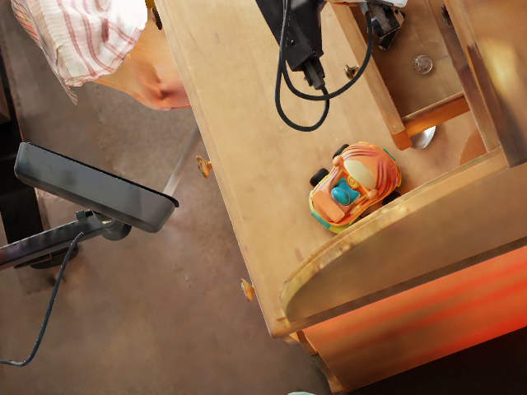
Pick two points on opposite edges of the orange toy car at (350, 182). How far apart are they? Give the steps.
Real size ≈ 12.2 cm
Opposite edges: (310, 207), (393, 157)
Size in the image = √((393 − 310)² + (207 − 157)²) = 97 px
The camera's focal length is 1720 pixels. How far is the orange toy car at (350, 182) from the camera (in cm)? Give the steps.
Distance from the camera = focal length × real size ÷ size in the image = 1720 × 12.2 ÷ 97 = 216.3 cm
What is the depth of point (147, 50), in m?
2.602
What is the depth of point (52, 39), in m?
2.268
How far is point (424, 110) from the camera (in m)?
1.983
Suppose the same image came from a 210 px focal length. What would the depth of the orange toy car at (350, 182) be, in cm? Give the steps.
Distance from the camera = focal length × real size ÷ size in the image = 210 × 12.2 ÷ 97 = 26.4 cm
